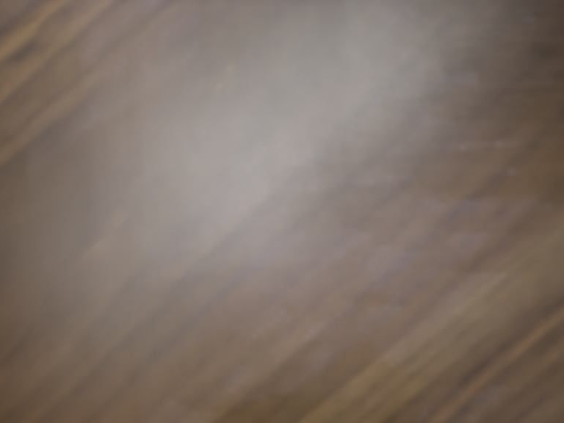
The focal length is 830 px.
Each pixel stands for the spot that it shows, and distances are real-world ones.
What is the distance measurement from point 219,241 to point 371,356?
0.126 ft

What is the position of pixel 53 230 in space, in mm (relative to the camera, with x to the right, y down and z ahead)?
(-46, 4, 167)

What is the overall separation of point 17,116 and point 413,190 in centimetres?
8.1

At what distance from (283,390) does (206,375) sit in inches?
0.62

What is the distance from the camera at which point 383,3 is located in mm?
168

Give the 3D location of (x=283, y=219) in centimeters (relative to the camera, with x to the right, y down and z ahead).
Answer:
(0.0, 0.2, 16.7)

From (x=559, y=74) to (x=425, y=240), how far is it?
1.70 inches

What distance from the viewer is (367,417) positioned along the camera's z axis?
0.547ft

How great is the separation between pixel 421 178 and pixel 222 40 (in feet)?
0.16

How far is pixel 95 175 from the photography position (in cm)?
16.7

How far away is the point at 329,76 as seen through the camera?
167 mm

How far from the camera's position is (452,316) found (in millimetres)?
167

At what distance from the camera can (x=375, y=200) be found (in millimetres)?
167

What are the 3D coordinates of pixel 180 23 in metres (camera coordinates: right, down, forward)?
(-0.021, -0.038, 0.168)

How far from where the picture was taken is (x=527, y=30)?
0.17 meters

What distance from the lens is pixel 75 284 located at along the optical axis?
0.547ft

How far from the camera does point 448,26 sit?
168 millimetres

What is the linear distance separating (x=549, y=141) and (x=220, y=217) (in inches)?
2.69
